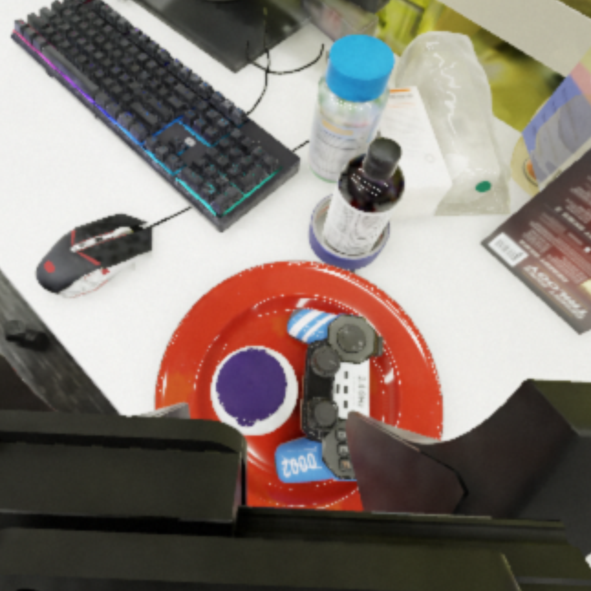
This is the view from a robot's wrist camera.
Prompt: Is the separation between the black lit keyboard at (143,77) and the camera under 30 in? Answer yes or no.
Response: yes

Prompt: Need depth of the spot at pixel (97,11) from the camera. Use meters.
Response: 0.47 m

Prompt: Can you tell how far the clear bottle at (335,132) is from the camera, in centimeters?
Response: 35 cm

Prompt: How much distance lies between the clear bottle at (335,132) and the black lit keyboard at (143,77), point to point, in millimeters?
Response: 268 mm

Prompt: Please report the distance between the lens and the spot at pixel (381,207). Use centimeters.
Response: 29 cm

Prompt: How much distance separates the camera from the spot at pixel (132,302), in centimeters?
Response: 35 cm

